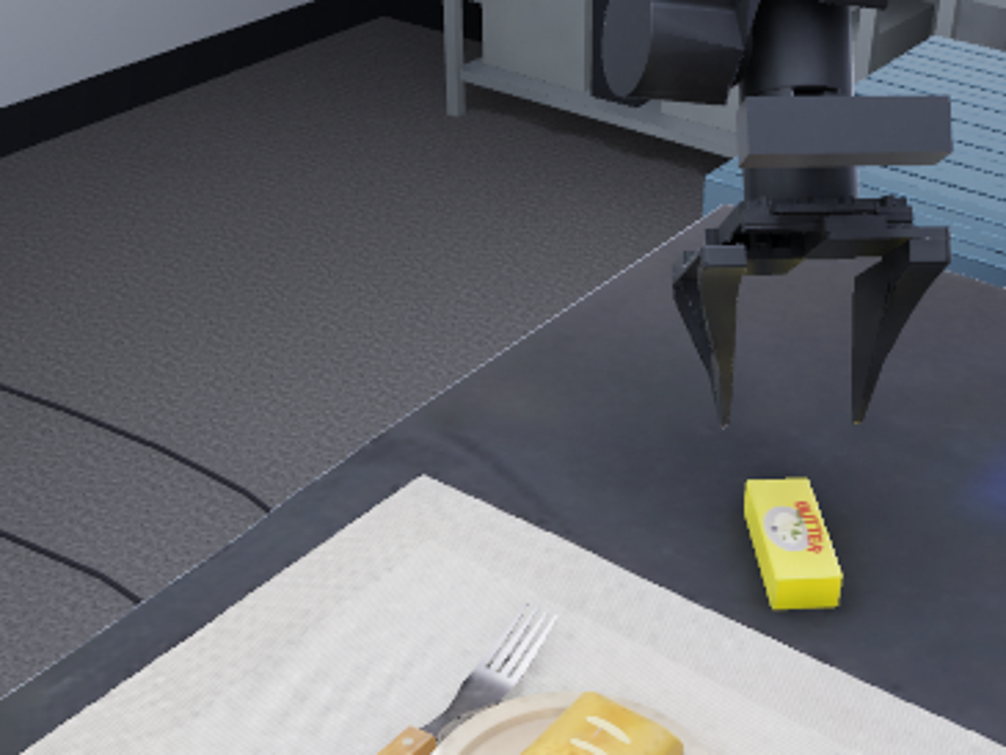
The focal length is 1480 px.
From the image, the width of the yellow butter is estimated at four centimetres.
